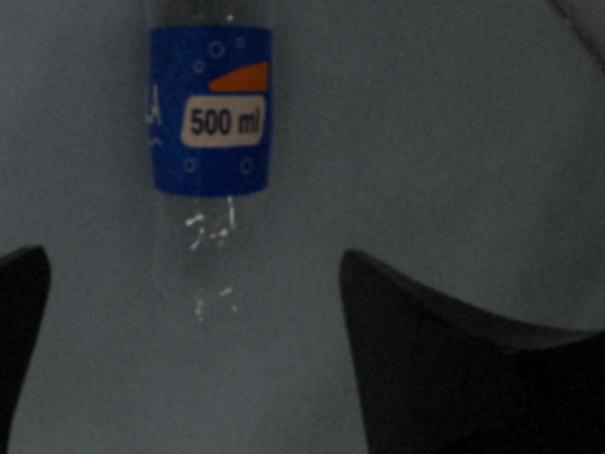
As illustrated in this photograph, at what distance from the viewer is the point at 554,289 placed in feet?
1.340

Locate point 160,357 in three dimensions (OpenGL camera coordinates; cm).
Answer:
(-8.2, -7.9, -28.3)

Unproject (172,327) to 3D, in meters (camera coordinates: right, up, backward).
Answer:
(-0.074, -0.060, -0.281)

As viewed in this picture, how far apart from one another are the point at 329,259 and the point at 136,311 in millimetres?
119

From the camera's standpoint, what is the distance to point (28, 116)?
0.219m

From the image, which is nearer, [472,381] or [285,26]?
[472,381]

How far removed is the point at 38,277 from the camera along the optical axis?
130 mm

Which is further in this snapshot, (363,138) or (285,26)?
(363,138)

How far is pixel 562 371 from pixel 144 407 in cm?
28.1

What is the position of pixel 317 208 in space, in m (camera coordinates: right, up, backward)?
(0.009, 0.011, -0.294)

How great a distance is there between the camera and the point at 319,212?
29.6 cm

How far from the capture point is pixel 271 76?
0.215 metres

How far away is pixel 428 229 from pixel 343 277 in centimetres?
19.4

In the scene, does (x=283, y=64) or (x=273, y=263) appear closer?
(x=283, y=64)

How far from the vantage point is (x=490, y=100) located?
0.325 m

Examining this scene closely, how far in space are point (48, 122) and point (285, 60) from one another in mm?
131

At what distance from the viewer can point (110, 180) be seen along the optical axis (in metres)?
0.244

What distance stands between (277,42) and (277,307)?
15.5 cm

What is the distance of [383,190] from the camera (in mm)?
309

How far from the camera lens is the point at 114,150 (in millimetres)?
241

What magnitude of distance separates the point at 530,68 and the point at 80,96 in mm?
307

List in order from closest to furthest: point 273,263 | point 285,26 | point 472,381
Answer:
point 472,381, point 285,26, point 273,263

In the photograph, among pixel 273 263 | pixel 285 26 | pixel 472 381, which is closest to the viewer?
pixel 472 381
